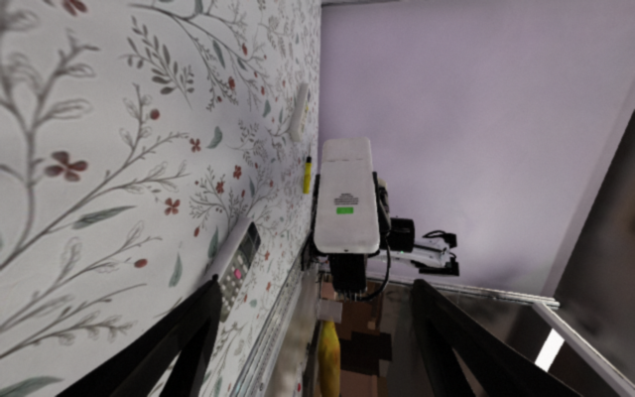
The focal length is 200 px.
1. How far do I shift left or right to line up with the slim white remote control seen at column 300, row 108?
left by 1.4 in
2. tool tip to the white remote control seen at column 355, row 233, distance please
3.2 in
3. left or right to line up w/ the point at column 130, row 20?
left
